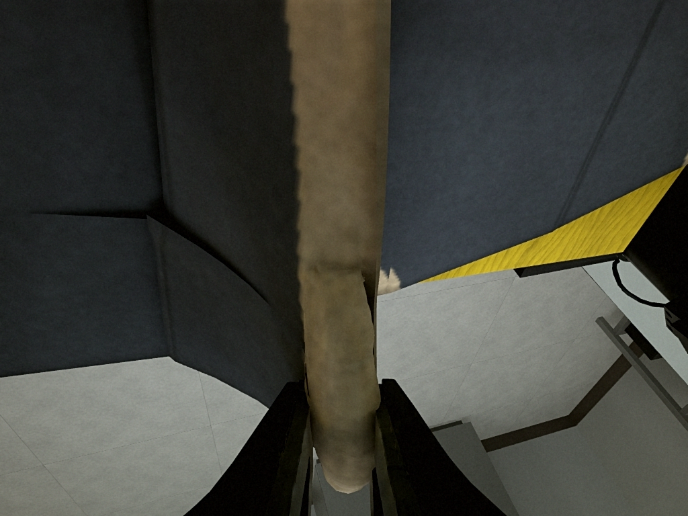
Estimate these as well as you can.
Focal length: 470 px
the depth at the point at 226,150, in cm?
Somewhere near 9.1 centimetres.
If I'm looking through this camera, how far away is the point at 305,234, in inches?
That's 3.2 inches.
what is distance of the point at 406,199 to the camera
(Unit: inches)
Approximately 6.5 inches.
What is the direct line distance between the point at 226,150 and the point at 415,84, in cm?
6.7 centimetres
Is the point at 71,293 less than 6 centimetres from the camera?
No
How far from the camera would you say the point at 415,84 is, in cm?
I'd say 13.4 centimetres.
